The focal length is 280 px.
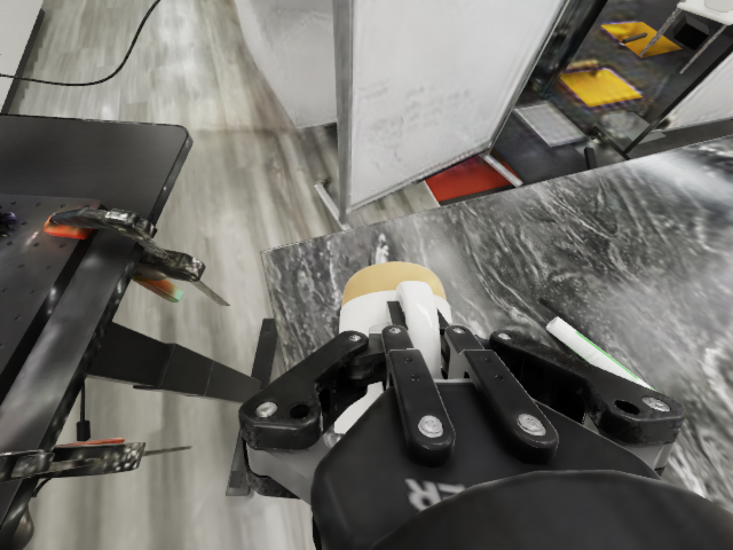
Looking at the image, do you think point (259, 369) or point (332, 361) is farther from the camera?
point (259, 369)

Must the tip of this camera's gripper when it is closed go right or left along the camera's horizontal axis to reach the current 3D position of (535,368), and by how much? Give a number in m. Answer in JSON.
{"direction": "right", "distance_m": 0.043}

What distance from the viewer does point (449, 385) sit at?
0.09 meters

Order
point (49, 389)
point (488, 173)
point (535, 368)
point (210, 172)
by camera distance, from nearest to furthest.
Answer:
1. point (535, 368)
2. point (49, 389)
3. point (210, 172)
4. point (488, 173)

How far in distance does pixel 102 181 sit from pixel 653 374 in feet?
2.12

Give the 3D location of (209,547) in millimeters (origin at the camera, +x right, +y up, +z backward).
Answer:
(-515, -890, -910)

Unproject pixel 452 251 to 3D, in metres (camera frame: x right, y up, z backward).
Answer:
(0.104, 0.028, -0.333)

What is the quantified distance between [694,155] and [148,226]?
2.558ft

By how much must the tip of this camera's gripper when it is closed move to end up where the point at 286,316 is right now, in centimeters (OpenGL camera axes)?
(-10.7, -1.7, -11.2)

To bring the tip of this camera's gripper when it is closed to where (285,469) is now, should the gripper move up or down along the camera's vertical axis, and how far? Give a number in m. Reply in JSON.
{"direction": "down", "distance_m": 0.026}

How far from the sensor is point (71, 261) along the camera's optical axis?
27.8 centimetres

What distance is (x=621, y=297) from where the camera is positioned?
1.039 feet

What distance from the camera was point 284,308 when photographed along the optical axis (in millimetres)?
288

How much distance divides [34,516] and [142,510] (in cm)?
34.0

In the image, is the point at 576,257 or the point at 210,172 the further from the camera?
the point at 210,172

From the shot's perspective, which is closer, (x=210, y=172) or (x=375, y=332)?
(x=375, y=332)

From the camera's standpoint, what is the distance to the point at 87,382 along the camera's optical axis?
1117 mm

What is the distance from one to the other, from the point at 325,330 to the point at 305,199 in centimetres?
147.4

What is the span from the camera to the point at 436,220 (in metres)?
0.35

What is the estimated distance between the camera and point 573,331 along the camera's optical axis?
27.5 centimetres

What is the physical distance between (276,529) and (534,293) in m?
1.16

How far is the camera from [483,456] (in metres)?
0.07

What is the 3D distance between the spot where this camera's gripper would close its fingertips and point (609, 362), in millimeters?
230

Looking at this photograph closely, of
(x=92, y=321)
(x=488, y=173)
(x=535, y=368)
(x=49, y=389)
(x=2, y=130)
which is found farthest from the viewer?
(x=488, y=173)

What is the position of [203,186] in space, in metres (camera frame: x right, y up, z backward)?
(-0.960, 0.522, -1.635)

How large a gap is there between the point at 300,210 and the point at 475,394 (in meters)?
1.61

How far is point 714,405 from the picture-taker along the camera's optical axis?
0.875ft
